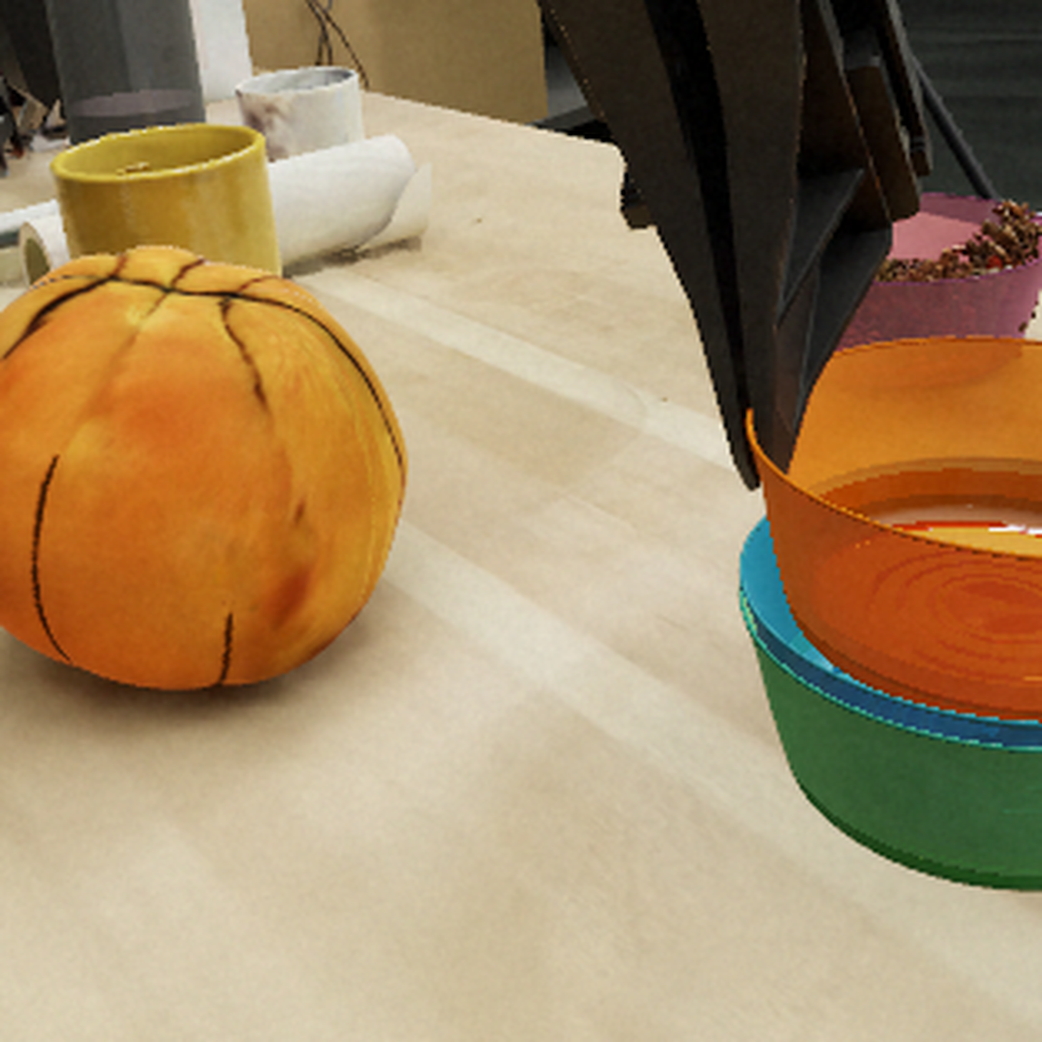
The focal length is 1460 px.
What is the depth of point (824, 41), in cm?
32.0
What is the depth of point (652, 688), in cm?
39.7
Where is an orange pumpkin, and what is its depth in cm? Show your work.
Pixel: (84, 449)
Edges: (101, 676), (238, 265)
Size in pixels = sqrt((238 - 101)^2 + (676 - 265)^2) = 433 px
True size: about 12.0 cm
Depth = focal length * true size / size in pixels = 1460 * 12.0 / 433 = 40.5 cm
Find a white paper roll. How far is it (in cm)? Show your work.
Pixel: (343, 207)
Edges: (342, 146), (361, 245)
Size in pixels = sqrt((361 - 342)^2 + (245 - 146)^2) = 101 px
True size: about 5.2 cm
Depth = focal length * true size / size in pixels = 1460 * 5.2 / 101 = 75.2 cm
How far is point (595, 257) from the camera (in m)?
0.744
